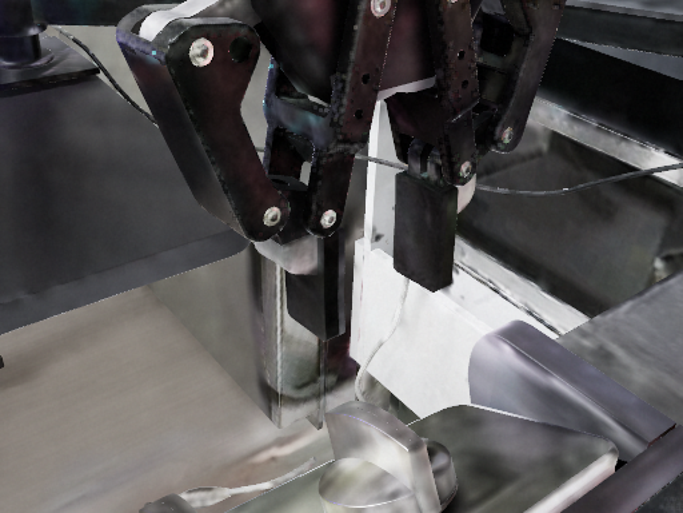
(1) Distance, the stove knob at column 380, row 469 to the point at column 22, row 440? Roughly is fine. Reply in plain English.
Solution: I'd say 140 cm.
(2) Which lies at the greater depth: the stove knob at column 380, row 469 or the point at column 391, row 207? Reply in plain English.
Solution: My answer is the point at column 391, row 207.
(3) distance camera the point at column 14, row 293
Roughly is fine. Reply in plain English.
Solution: I'd say 36 cm.
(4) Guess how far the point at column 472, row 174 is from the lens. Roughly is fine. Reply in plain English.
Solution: Around 25 cm.
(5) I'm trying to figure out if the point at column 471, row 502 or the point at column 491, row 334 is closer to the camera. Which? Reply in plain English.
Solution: The point at column 471, row 502 is closer to the camera.
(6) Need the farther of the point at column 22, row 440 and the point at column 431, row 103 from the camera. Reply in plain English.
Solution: The point at column 22, row 440, it's more distant.
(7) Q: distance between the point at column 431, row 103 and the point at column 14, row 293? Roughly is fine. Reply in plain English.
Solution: About 23 cm apart.
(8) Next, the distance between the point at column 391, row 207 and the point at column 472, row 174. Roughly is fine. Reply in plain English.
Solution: approx 105 cm
